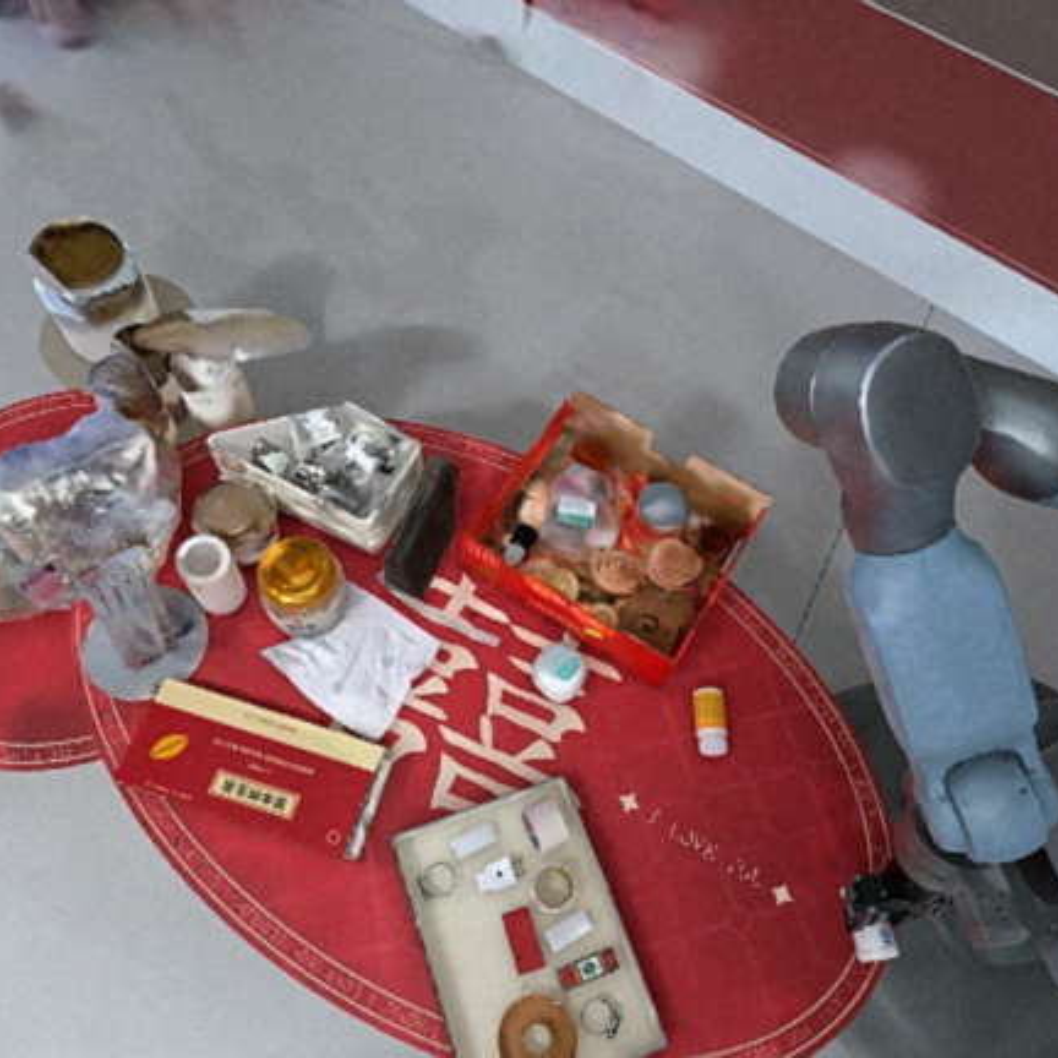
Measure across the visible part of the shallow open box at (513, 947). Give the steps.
Physical size ~ 21.5 cm
Endpoints: (431, 977), (616, 910)
Size in the image = sqrt((616 - 431)**2 + (977 - 910)**2) = 197 px
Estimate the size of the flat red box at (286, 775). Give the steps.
Physical size ~ 29.2 cm
Endpoints: (140, 727), (377, 806)
Size in the image = sqrt((377 - 140)**2 + (806 - 727)**2) = 250 px
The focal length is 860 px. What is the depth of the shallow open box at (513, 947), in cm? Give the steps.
Distance = focal length * physical size / size in the image = 860 * 21.5 / 197 = 93.9 cm
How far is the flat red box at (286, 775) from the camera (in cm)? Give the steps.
Distance = focal length * physical size / size in the image = 860 * 29.2 / 250 = 100.4 cm
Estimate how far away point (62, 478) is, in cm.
108.5
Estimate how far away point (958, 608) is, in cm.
60.4
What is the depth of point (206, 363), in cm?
118.8
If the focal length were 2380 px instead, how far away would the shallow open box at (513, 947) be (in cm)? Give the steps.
Distance = focal length * physical size / size in the image = 2380 * 21.5 / 197 = 259.7 cm
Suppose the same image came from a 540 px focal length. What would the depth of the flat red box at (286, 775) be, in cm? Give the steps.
Distance = focal length * physical size / size in the image = 540 * 29.2 / 250 = 63.1 cm
